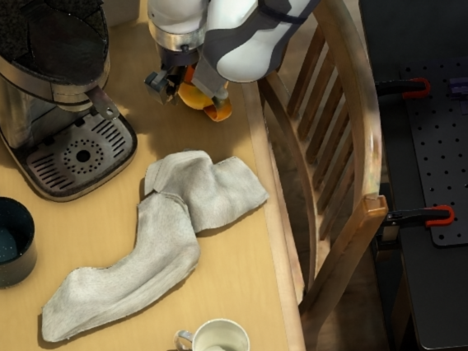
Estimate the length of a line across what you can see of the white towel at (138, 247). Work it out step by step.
Physical size ~ 38.9 cm
Edge pixels: (44, 339), (234, 156)
Apparent size = sqrt((234 - 44)**2 + (339 - 156)**2) = 264 px
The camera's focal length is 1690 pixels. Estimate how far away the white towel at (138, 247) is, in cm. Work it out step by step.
Depth = focal length * physical size / apparent size = 1690 * 38.9 / 264 = 249.0 cm
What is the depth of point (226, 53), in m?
2.12
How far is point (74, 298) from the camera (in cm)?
234.5
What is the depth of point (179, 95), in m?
2.54
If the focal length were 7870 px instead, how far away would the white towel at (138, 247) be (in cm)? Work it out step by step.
Depth = focal length * physical size / apparent size = 7870 * 38.9 / 264 = 1159.6 cm
